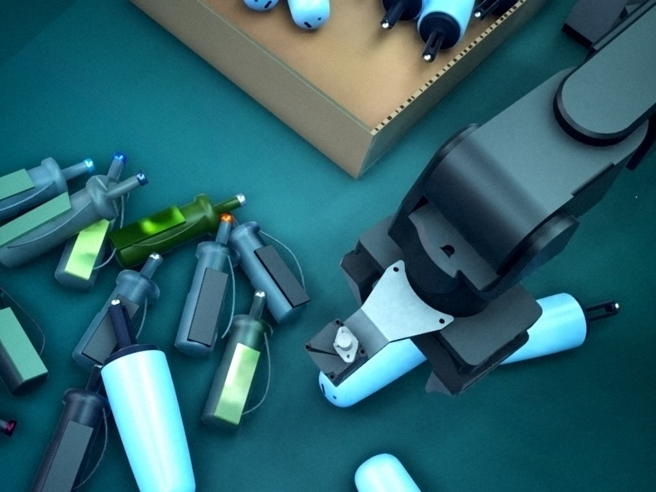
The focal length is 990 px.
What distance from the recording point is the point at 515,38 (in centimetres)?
89.6

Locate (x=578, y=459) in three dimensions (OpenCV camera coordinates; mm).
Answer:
(172, 147, 680)

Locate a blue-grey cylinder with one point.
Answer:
(270, 269)

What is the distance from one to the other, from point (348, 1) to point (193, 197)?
25.8cm

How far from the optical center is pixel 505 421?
0.682 m

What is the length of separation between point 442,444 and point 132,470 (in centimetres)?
20.7

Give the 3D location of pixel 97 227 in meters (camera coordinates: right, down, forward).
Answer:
(-0.154, -0.013, 0.659)

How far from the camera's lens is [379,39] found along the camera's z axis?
2.786 ft

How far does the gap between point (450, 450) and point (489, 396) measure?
5.3cm

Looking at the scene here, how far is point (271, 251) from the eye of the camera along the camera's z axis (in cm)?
68.1

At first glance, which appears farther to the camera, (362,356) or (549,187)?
(362,356)

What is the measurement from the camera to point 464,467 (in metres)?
0.656

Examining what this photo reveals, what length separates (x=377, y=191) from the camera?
0.764 m

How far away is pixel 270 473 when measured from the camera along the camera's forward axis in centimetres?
62.3

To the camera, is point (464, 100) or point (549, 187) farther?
point (464, 100)

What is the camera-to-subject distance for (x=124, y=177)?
28.20 inches

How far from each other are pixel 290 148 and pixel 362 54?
125 mm

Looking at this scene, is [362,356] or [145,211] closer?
[362,356]
